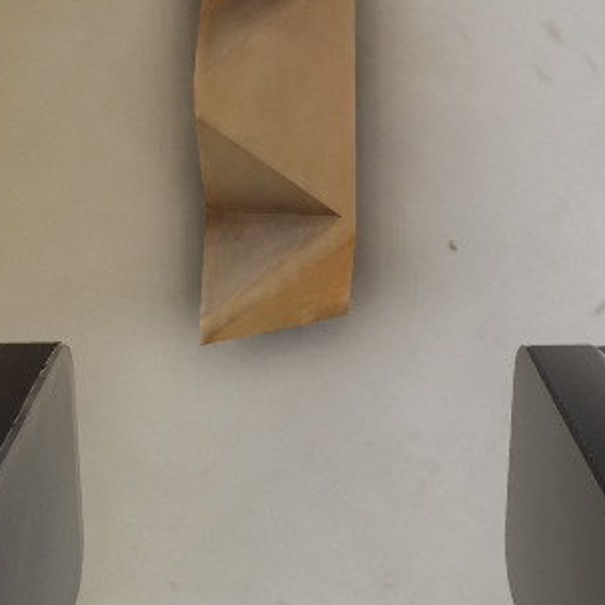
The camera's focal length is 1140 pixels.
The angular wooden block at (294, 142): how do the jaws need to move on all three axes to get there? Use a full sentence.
Your fingertips get to the angular wooden block at (294, 142) if you move the hand 0 cm to the left, 1 cm up and 6 cm forward.
